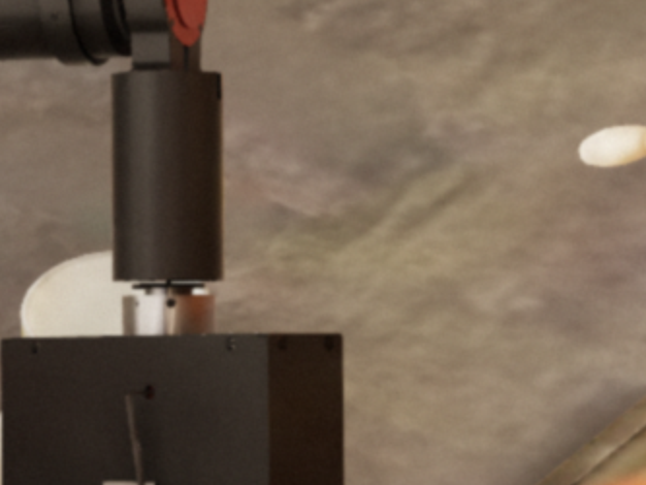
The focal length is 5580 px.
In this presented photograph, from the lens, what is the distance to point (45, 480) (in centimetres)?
216.2

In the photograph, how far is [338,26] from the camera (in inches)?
102.62

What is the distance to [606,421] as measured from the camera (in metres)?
2.371

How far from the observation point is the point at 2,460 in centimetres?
217.7

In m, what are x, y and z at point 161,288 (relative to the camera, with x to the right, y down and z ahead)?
(-0.062, 0.017, 2.140)

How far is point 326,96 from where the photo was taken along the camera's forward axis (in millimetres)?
2563

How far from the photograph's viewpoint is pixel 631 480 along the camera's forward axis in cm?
226.5

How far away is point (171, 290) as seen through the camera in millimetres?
2141

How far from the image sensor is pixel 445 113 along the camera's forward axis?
255.0 centimetres

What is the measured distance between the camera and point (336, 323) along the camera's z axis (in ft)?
7.969

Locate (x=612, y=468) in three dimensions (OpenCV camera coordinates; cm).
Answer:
(11.8, 9.2, 227.4)
